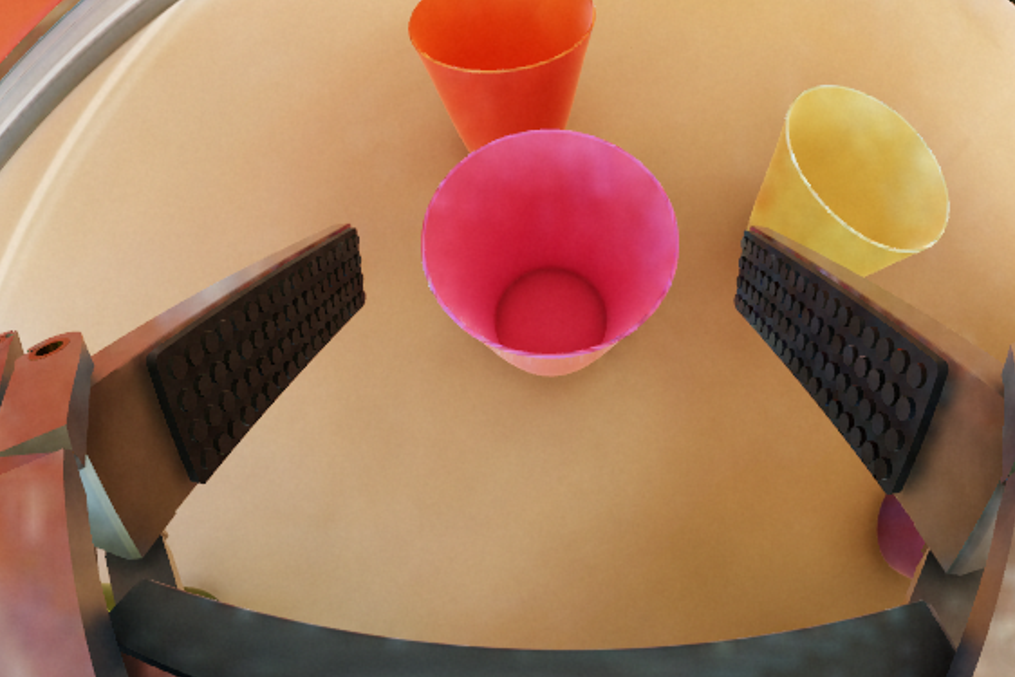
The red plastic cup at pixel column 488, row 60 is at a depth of 23.4 cm.
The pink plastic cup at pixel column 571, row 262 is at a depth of 22.4 cm.
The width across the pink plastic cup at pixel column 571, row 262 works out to 8.0 cm.
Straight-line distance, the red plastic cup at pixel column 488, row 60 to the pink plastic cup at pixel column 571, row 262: 11.8 cm.
